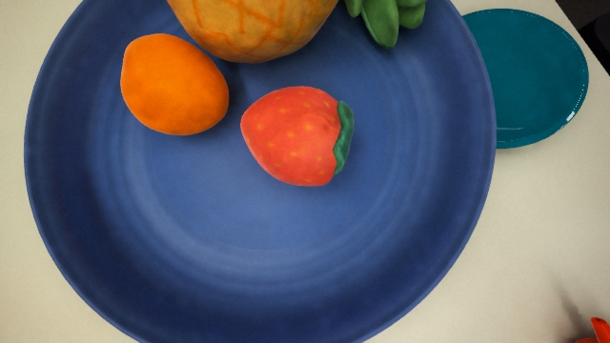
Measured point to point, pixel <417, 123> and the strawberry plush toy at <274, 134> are 10 centimetres apart.
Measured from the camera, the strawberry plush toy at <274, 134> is 8 centimetres away.
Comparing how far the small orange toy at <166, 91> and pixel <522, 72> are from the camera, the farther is pixel <522, 72>.
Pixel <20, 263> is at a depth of 13 centimetres.
